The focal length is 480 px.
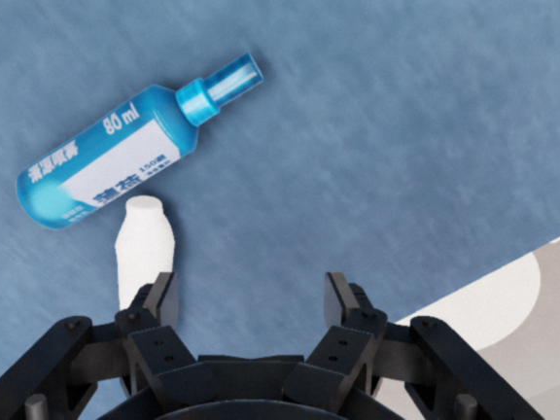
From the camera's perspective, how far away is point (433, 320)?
157 millimetres

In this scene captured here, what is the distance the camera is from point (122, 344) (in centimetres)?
14.7

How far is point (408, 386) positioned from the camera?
16.0 centimetres

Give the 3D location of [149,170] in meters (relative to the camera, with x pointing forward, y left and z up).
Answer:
(0.272, 0.076, 0.023)

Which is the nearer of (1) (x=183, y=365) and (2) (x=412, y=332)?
(1) (x=183, y=365)

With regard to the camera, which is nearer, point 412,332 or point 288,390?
point 288,390

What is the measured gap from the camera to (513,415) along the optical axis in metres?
0.113

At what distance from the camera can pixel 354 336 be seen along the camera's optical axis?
0.138 meters

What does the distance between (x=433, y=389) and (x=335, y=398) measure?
0.060 metres

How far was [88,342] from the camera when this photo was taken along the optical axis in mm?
149

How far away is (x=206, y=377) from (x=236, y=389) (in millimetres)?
13

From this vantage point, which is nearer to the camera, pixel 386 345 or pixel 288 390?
pixel 288 390

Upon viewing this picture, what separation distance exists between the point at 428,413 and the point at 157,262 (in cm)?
20.3

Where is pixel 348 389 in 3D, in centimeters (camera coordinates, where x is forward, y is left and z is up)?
(12.1, -1.7, -4.5)

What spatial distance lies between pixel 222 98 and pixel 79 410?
175mm

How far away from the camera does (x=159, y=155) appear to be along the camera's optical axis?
0.264 m

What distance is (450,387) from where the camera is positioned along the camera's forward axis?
0.133 meters
